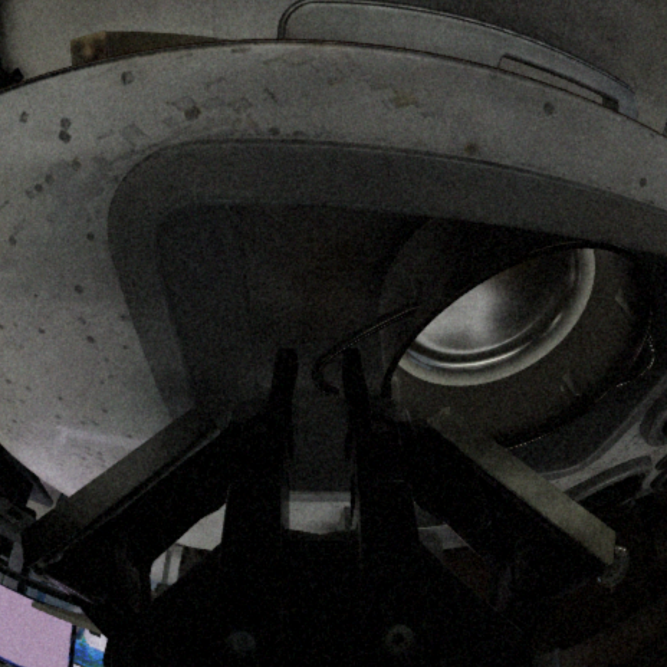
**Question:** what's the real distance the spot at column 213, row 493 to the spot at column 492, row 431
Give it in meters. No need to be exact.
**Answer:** Around 0.15 m

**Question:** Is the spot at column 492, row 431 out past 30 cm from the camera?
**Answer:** No

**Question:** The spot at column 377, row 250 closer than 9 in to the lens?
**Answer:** Yes

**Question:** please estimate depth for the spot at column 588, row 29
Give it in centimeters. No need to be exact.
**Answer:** Around 39 cm

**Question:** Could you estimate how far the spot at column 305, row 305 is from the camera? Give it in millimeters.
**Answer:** Around 184 mm

